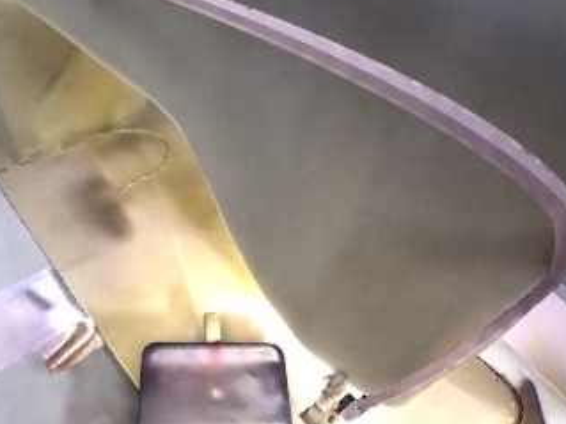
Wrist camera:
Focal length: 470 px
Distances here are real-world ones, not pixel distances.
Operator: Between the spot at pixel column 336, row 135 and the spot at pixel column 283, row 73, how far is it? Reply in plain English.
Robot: The distance separating the spot at pixel column 283, row 73 and the spot at pixel column 336, row 135 is roughly 2.0 cm.
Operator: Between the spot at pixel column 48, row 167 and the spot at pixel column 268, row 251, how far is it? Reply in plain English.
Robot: The distance separating the spot at pixel column 268, row 251 and the spot at pixel column 48, row 167 is roughly 25.5 cm.
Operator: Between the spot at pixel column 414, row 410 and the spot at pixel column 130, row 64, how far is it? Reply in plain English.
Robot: The distance separating the spot at pixel column 130, row 64 and the spot at pixel column 414, row 410 is roughly 22.2 cm.
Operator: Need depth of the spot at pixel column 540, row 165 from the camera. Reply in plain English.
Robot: The spot at pixel column 540, row 165 sits 7.8 cm from the camera.
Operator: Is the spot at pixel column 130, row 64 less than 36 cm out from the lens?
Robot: yep
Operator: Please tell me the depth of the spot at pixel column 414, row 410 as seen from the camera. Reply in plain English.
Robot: The depth of the spot at pixel column 414, row 410 is 26.0 cm.
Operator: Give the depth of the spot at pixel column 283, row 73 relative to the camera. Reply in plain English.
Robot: Along the camera's viewing axis, the spot at pixel column 283, row 73 is 12.2 cm out.
